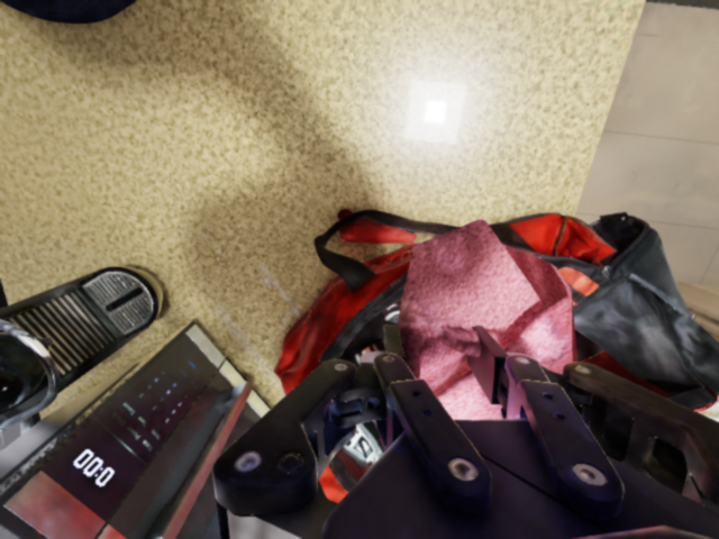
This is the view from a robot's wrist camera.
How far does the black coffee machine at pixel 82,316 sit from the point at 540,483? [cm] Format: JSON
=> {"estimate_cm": 53.1}
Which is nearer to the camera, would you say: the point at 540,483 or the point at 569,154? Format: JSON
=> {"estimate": "point at 540,483"}
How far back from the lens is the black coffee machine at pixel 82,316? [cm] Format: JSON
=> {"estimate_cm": 41.4}
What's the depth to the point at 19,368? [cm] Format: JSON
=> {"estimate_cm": 30.4}
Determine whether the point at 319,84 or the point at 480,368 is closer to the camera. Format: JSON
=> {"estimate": "point at 480,368"}
